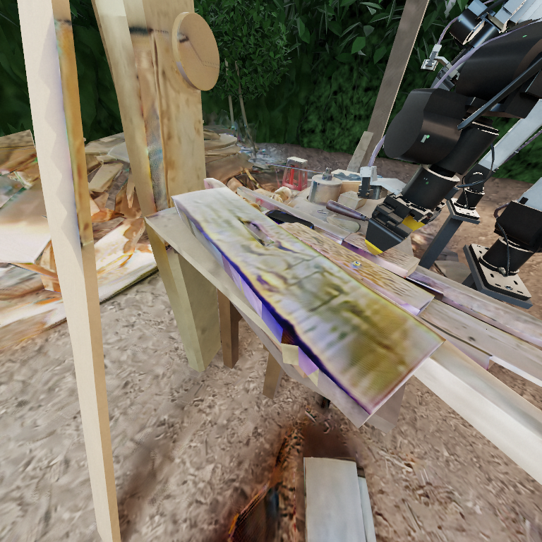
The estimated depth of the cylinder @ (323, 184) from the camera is 680 millimeters.
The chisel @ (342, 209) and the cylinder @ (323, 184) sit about 107 millimeters from each other.
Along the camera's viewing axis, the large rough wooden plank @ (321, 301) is 218 millimeters out.
